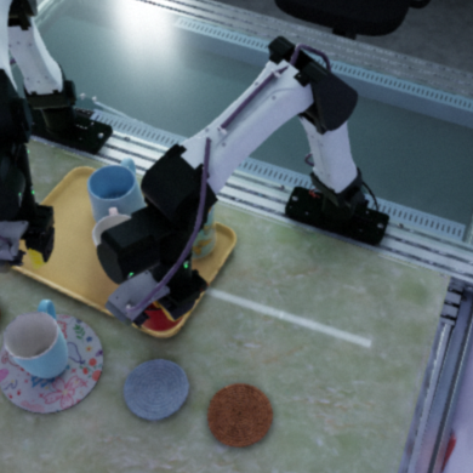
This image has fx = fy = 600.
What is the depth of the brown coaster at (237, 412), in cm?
97.8
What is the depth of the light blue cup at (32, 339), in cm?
97.1
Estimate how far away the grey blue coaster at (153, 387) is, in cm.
95.5
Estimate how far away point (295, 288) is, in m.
1.104
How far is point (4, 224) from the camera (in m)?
0.839
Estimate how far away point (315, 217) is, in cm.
116.4
